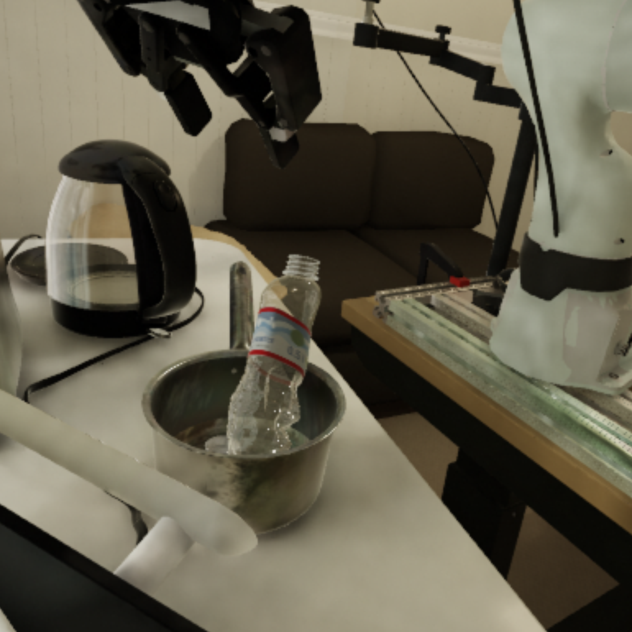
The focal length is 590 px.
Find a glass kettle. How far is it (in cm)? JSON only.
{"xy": [92, 245], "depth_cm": 63.4}
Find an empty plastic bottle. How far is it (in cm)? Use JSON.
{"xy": [276, 370], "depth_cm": 47.2}
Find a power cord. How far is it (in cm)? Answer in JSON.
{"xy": [82, 366], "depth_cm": 60.8}
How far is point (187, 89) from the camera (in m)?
0.374
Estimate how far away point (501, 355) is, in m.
0.676
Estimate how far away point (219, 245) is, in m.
1.025
